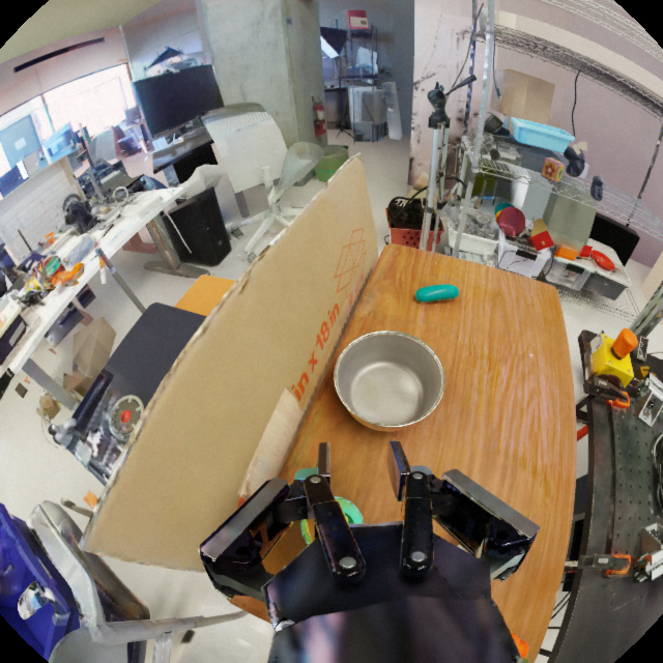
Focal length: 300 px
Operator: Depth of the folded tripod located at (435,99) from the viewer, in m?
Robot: The distance between the lens and the folded tripod located at (435,99) is 0.885 m.
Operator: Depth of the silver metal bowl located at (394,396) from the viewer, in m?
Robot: The distance between the lens and the silver metal bowl located at (394,396) is 0.342 m.
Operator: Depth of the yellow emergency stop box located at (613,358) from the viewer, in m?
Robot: The distance between the lens and the yellow emergency stop box located at (613,358) is 0.330 m.
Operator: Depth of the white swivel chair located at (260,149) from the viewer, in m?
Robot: The distance between the lens and the white swivel chair located at (260,149) is 1.540 m.
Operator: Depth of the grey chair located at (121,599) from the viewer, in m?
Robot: The distance between the lens and the grey chair located at (121,599) is 0.333 m.
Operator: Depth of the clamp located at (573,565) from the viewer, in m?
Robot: The distance between the lens and the clamp located at (573,565) is 0.207 m.
